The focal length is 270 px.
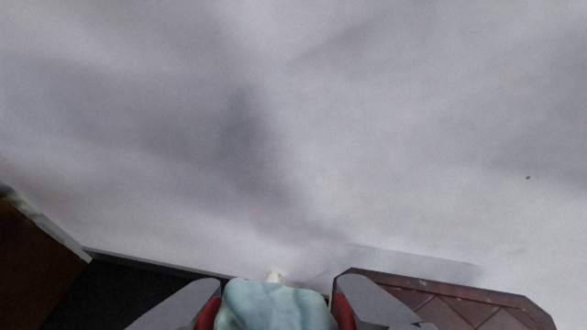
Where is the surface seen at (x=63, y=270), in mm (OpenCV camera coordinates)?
(-811, 374, 956)

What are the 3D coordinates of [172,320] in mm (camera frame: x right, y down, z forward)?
(-55, 71, 123)

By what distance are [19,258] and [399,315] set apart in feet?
3.701

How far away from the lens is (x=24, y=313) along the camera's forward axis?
848mm

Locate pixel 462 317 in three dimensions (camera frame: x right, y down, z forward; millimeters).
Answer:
(279, 252, 447)

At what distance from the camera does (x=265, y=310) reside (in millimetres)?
142

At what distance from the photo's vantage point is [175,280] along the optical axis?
1.013 m

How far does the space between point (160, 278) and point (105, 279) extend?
0.676 ft

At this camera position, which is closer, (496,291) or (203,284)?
(203,284)

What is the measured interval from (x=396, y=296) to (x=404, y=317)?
0.407 m

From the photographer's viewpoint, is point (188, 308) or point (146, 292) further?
point (146, 292)

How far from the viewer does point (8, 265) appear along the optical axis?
0.785m

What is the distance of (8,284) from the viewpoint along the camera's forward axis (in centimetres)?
79.3

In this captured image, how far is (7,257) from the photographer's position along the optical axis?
0.780 metres

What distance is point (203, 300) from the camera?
0.139m

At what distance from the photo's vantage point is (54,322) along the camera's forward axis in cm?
91.9

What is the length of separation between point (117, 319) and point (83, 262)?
0.903 ft

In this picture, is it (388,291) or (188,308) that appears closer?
(188,308)

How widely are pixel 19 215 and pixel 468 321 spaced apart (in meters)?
1.147

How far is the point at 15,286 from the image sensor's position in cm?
81.0

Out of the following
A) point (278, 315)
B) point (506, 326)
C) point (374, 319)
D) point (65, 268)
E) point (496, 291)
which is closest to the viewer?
point (374, 319)

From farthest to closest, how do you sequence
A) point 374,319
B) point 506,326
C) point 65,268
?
point 65,268 → point 506,326 → point 374,319

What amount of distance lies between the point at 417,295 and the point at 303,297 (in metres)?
0.419
